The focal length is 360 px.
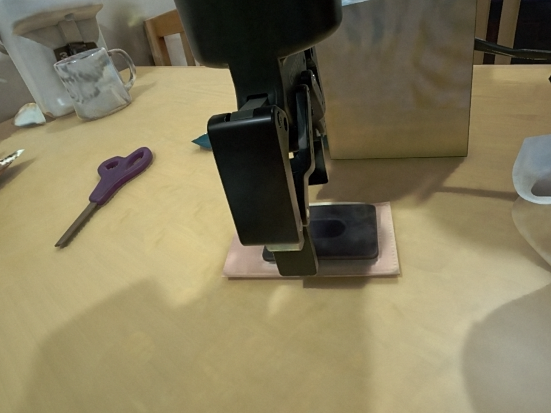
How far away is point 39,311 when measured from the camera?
270 mm

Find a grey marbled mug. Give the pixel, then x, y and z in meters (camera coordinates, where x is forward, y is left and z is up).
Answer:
[93,81], at (0.639, 0.325, 0.223)

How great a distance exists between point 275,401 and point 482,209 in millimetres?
182

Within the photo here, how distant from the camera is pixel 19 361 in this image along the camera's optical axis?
0.768 ft

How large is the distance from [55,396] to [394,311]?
0.199 metres

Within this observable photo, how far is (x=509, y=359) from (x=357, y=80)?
0.216 metres

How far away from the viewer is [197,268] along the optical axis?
0.267 m

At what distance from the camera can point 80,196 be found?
41.6 centimetres

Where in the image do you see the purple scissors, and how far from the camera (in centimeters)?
(104,189), 39.3 centimeters

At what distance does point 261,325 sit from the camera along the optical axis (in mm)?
214

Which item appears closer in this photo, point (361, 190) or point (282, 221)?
point (282, 221)

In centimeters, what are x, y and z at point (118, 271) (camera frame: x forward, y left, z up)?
(28.6, 12.6, -5.2)

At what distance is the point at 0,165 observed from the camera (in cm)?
50.7

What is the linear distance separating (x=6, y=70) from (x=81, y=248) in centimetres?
81.0

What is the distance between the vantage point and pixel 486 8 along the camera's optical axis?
639mm

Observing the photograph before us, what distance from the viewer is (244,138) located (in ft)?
0.442

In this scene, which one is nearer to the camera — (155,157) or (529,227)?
(529,227)

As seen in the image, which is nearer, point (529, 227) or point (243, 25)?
point (243, 25)

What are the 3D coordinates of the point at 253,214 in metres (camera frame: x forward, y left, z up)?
(0.151, 0.009, -0.003)
